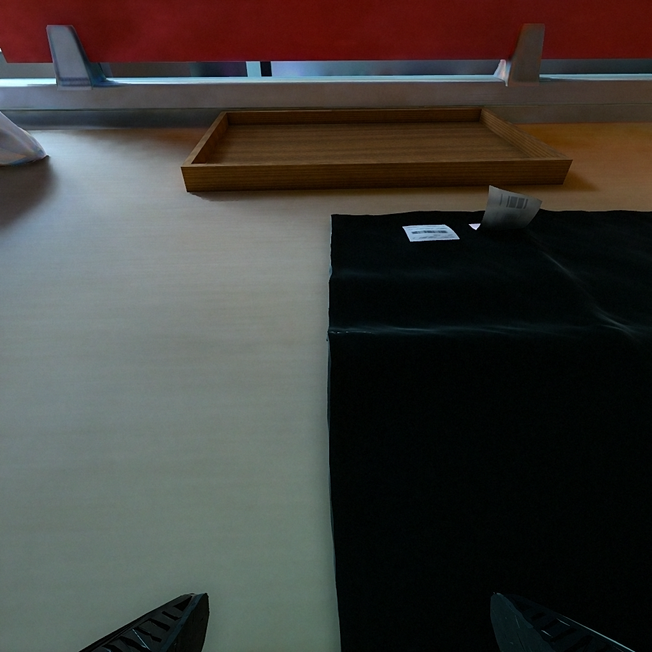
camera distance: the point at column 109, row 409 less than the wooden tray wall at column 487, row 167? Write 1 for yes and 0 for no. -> 1
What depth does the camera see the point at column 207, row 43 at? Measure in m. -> 0.542 meters.
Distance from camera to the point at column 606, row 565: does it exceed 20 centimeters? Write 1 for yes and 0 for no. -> 0
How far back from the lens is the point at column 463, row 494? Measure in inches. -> 5.5 inches.
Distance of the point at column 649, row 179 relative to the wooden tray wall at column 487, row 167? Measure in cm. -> 18.7 centimeters.
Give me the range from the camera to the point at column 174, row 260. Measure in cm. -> 27.8 centimeters.
